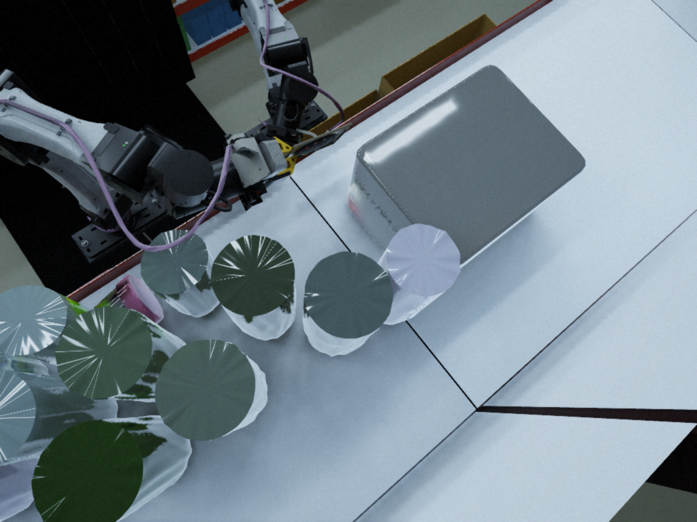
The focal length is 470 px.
[INFO] the point at x=191, y=247 ↔ the drain cover at pixel x=310, y=144 distance: 24 centimeters
[INFO] the point at x=164, y=1 ↔ the point at x=433, y=228 distance: 189 centimeters
[INFO] the grey rounded container at pixel x=491, y=185 ↔ the point at x=131, y=485 distance: 56 centimeters
[INFO] the point at x=227, y=266 ↔ the point at x=76, y=128 distance: 30 centimeters
[INFO] farther item, the grey rounded container at pixel x=491, y=185 vs the point at x=164, y=1: The point at x=164, y=1
[INFO] measured depth of the drain cover at pixel x=310, y=144: 70 centimeters
[INFO] the point at x=83, y=341 range from camera: 48 centimeters
[INFO] closer to camera (the point at x=433, y=228 vs the point at x=131, y=485): The point at x=131, y=485
